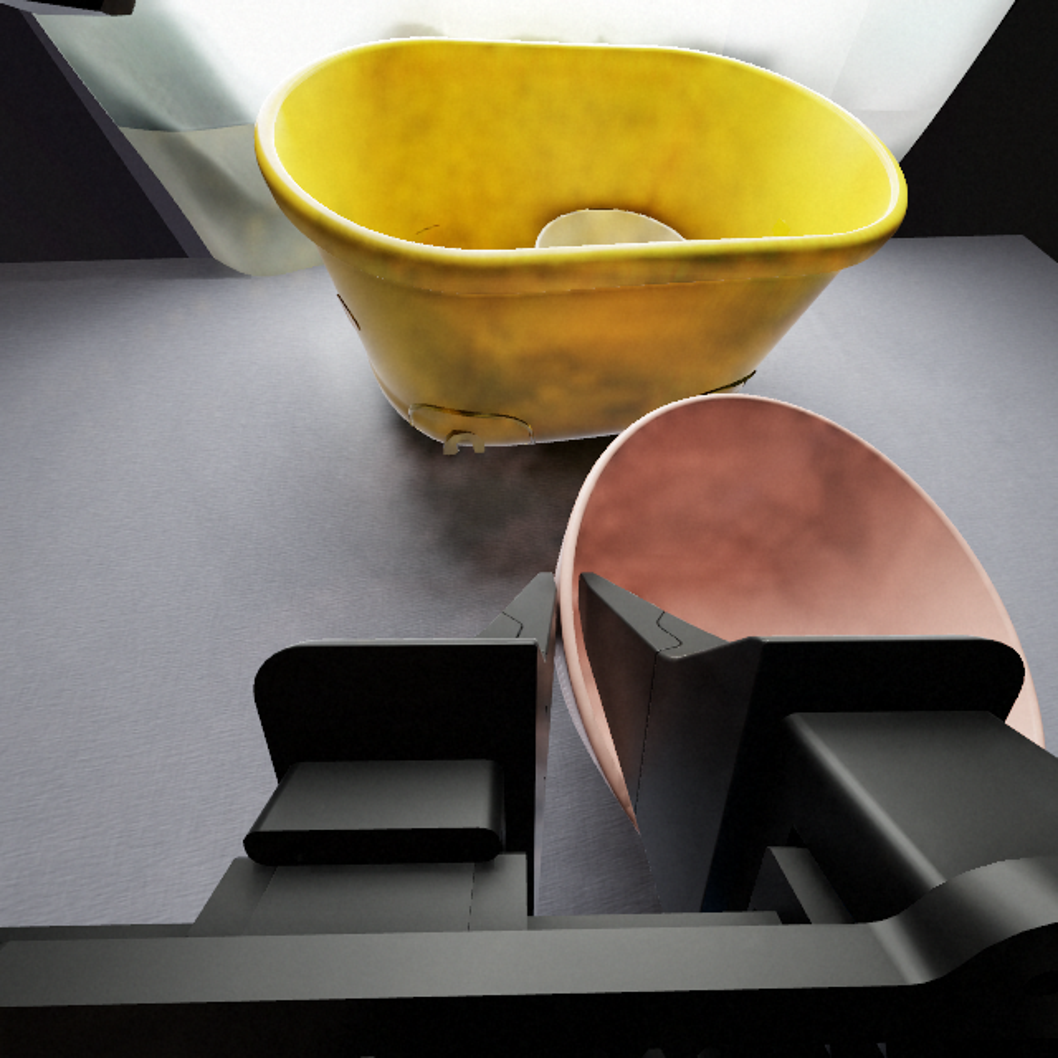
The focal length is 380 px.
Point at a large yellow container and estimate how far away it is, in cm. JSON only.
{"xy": [586, 352], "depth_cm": 18.1}
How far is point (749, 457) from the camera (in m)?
0.151
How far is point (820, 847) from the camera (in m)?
0.035
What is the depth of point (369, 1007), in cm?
2.4
